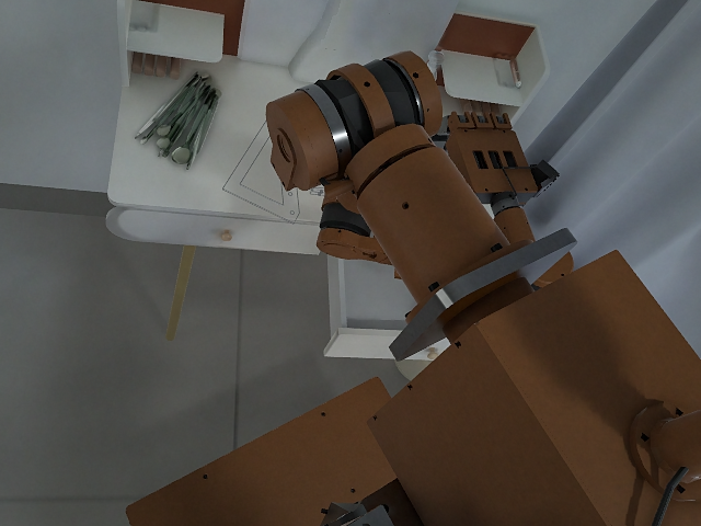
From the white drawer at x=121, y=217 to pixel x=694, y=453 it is 98.7 cm.
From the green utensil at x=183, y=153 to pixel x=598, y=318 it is 85.5 cm.
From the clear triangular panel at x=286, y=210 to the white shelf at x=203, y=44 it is 34.2 cm.
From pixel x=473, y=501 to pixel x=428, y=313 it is 18.0 cm.
